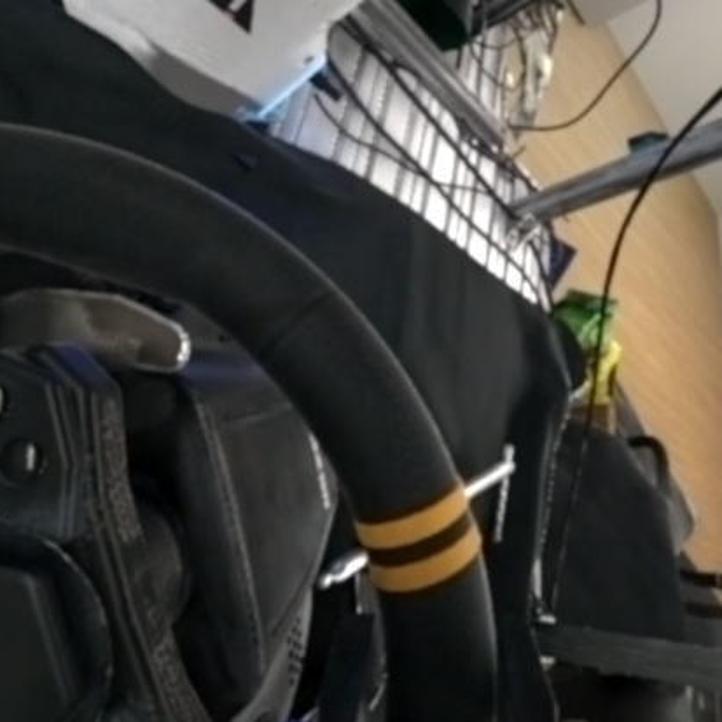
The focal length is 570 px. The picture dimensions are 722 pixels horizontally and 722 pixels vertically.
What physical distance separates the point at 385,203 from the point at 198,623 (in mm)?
415

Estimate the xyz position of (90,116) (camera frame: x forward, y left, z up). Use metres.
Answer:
(0.363, 0.164, 0.154)

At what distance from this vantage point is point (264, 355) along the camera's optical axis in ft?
0.445

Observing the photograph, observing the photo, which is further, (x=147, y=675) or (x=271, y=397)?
(x=271, y=397)

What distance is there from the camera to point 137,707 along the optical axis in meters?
0.169

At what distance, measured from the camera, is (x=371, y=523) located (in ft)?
0.443

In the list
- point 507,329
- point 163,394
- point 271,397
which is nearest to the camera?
point 163,394

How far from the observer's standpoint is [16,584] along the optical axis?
16.0 cm

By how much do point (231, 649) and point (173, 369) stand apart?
0.110 m

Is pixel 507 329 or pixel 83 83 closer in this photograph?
pixel 83 83

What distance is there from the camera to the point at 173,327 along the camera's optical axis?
7.34 inches

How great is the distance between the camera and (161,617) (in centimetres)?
18.1

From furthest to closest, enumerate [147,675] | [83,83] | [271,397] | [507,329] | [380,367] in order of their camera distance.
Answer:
[507,329]
[83,83]
[271,397]
[147,675]
[380,367]

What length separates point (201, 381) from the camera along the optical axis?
232mm

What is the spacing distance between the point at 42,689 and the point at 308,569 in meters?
0.128

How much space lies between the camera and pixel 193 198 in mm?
137

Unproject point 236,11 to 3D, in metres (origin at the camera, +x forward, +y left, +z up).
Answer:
(0.306, 0.066, 0.193)

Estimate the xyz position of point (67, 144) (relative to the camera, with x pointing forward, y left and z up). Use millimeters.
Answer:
(140, 68, 52)

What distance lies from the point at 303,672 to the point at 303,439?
215 mm

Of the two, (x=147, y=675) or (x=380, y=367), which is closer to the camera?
(x=380, y=367)

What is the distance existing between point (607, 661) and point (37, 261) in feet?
1.758

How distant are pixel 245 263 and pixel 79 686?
0.117 meters

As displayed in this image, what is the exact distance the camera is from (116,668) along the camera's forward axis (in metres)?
0.169
